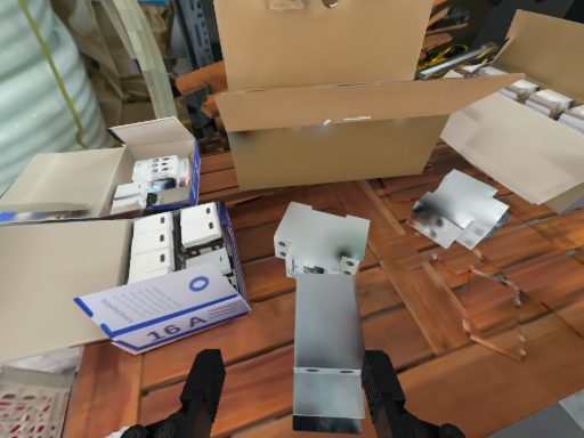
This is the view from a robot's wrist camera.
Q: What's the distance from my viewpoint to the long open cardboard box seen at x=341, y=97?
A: 8.5 in
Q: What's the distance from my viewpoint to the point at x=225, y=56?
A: 12.2 in
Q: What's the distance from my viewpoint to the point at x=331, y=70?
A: 13.3 in
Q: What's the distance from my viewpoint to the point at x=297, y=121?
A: 10.6 in
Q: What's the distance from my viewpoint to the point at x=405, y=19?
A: 12.3 in
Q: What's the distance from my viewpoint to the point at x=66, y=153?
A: 13.1 in
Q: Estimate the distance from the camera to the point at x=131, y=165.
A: 14.5 in
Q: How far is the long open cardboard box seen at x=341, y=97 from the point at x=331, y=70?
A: 6.2 in
